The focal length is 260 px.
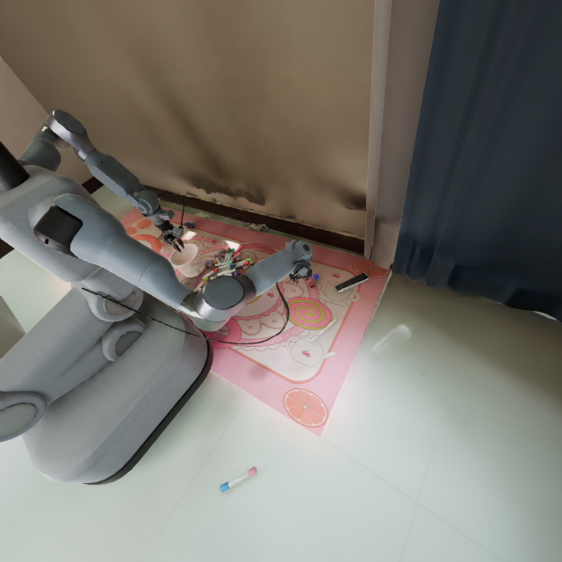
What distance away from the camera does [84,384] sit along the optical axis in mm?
854

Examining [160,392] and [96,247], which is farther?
[160,392]

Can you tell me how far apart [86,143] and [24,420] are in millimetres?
949

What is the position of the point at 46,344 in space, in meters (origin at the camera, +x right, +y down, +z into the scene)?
(-0.672, 0.183, 0.737)

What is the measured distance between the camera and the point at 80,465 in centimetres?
72.6

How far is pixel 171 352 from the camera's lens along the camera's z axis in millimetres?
871

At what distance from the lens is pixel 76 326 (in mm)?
765

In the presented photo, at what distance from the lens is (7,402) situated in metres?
0.681

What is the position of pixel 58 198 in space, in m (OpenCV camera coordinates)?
(-0.456, -0.168, 0.526)

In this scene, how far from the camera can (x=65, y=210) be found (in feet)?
1.694

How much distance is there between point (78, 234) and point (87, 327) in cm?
40.0

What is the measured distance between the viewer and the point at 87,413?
787 millimetres

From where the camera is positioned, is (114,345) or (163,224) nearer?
(114,345)

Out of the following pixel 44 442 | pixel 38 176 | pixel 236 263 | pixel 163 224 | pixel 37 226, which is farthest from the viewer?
pixel 236 263

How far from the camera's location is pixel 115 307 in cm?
81.5

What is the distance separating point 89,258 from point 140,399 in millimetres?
494

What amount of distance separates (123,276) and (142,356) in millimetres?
433

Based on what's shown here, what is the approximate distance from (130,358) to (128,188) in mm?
684

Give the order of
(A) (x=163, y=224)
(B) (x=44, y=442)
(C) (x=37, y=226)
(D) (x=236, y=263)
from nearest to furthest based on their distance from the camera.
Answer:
1. (C) (x=37, y=226)
2. (B) (x=44, y=442)
3. (A) (x=163, y=224)
4. (D) (x=236, y=263)

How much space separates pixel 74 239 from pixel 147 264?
5.62 inches

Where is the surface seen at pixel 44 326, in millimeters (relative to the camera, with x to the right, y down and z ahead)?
(-714, 137, 775)

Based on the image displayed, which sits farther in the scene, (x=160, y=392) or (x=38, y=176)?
(x=160, y=392)

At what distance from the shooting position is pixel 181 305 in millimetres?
567
